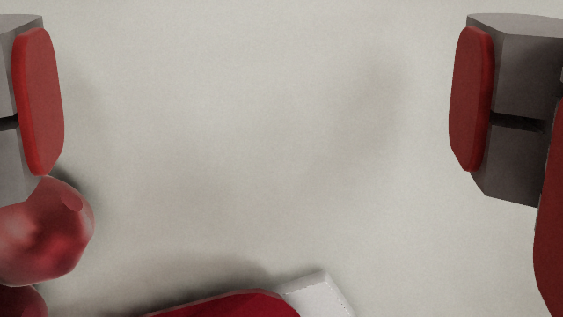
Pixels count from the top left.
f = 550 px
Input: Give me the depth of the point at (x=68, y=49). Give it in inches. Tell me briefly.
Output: Roughly 8.7 inches from the viewpoint.
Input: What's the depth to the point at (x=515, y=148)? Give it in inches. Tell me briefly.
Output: 4.4 inches, roughly.
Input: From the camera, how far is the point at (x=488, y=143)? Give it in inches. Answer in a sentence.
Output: I'd say 4.5 inches.
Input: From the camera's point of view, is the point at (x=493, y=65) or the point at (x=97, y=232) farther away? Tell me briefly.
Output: Looks like the point at (x=97, y=232).
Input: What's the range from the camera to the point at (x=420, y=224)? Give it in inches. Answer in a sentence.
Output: I'd say 10.5 inches.
